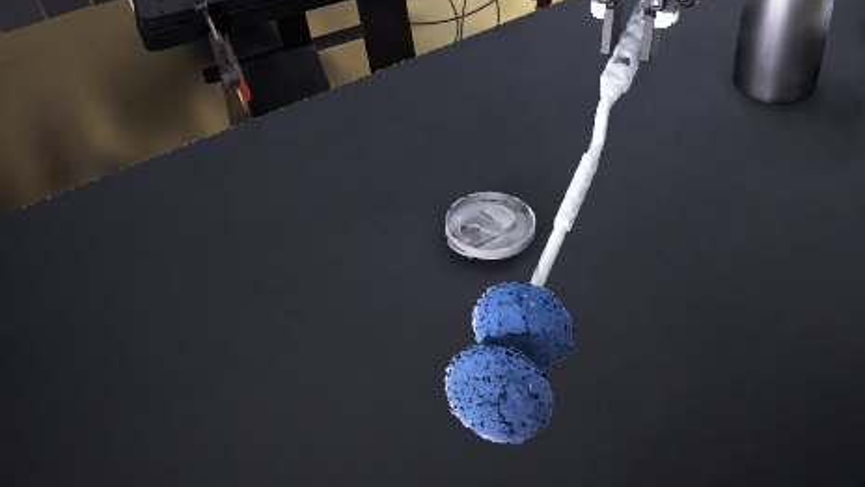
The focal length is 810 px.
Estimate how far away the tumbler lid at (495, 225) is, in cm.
79.2
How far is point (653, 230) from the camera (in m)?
0.774
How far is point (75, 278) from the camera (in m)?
0.787
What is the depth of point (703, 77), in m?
0.959
